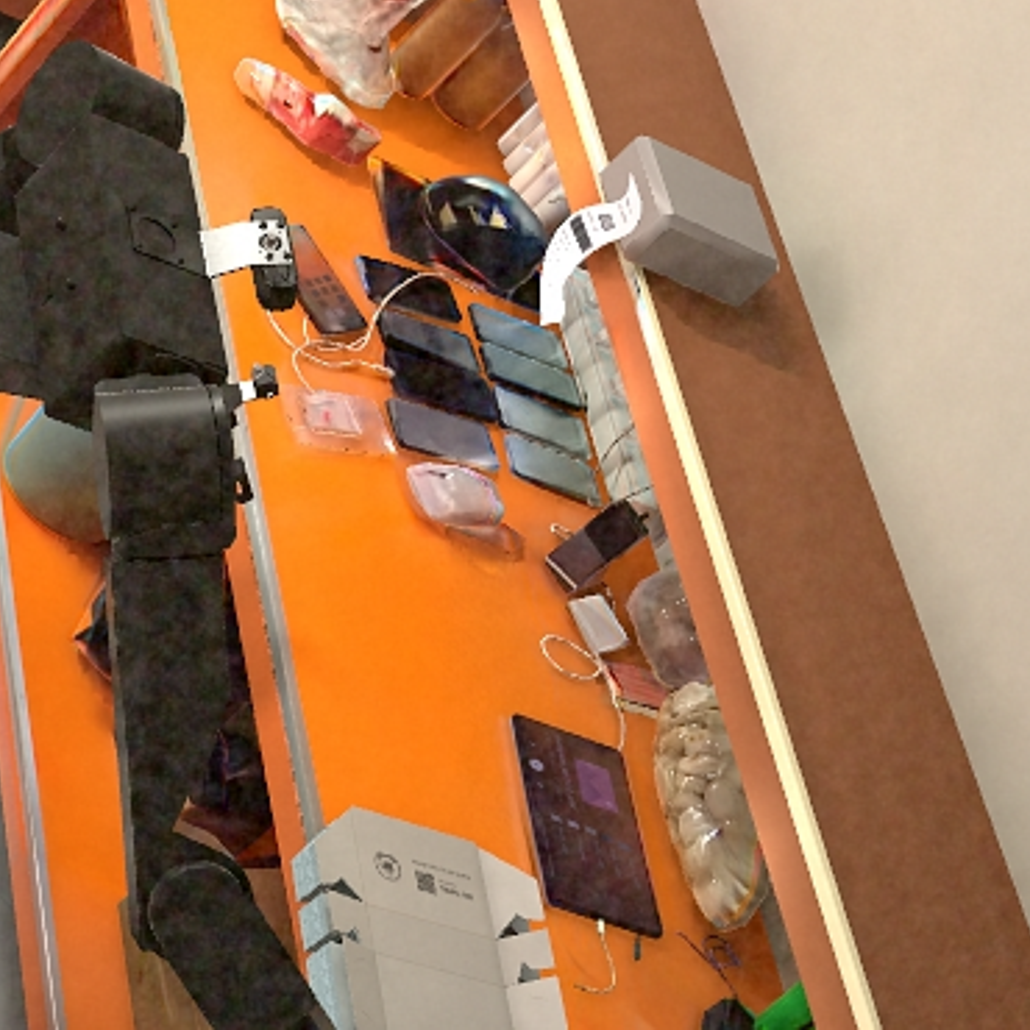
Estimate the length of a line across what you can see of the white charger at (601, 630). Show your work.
Physical size ≈ 7.5 cm
Opposite edges: (582, 598), (613, 650)
Size in pixels = sqrt((613 - 582)^2 + (650 - 598)^2) = 61 px
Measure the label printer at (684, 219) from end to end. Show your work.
Physical size ≈ 23.3 cm
Opposite edges: (601, 181), (779, 263)
Size in pixels = sqrt((779 - 601)^2 + (263 - 181)^2) = 196 px
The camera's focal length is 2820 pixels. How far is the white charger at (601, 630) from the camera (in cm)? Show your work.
Depth = focal length * physical size / size in pixels = 2820 * 7.5 / 61 = 346.7 cm
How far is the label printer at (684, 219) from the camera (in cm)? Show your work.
Depth = focal length * physical size / size in pixels = 2820 * 23.3 / 196 = 335.2 cm
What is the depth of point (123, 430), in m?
2.27
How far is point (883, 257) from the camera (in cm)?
347.3
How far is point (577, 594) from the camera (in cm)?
347.7
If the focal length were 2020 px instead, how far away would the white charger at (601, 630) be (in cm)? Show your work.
Depth = focal length * physical size / size in pixels = 2020 * 7.5 / 61 = 248.4 cm
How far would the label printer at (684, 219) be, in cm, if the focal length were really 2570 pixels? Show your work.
Depth = focal length * physical size / size in pixels = 2570 * 23.3 / 196 = 305.5 cm
